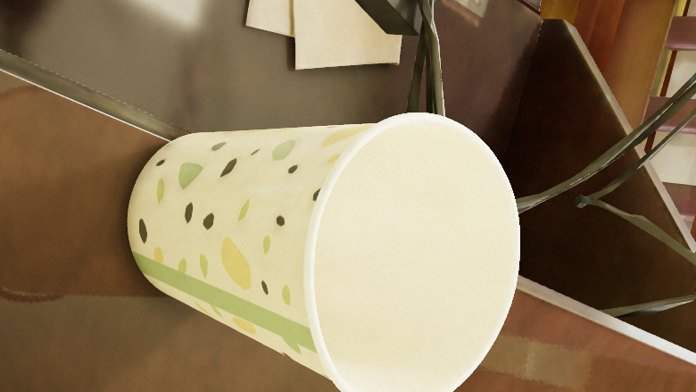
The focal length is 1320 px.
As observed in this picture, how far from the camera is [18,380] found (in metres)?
0.427

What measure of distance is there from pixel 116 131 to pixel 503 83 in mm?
545

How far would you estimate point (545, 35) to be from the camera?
3.169 feet

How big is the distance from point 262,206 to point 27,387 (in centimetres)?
10.7

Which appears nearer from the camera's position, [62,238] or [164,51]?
[62,238]

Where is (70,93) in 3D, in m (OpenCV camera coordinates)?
(-0.089, -0.033, 0.432)

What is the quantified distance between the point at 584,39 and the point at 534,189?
2.487ft

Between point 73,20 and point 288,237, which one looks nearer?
point 288,237

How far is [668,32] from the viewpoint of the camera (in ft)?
4.999

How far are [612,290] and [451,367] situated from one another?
467mm

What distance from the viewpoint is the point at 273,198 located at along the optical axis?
38.1 centimetres

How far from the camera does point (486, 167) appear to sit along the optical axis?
1.336 ft

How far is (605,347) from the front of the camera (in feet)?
2.091

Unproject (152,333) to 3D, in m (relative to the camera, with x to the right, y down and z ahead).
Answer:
(-0.067, 0.047, 0.459)

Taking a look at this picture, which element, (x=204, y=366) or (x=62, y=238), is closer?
(x=62, y=238)

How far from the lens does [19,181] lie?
420 millimetres

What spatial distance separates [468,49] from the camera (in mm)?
922
